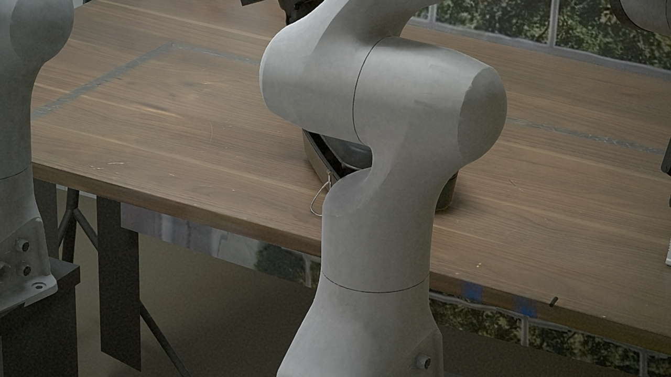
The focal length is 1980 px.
The depth of pixel <107, 228> is 3.64 metres.
Of pixel <189, 244> and pixel <576, 180>, the one with the larger depth is pixel <189, 244>.
Measured in 3D, the distance from pixel <32, 120> to pixel <107, 228> is 0.92 metres.
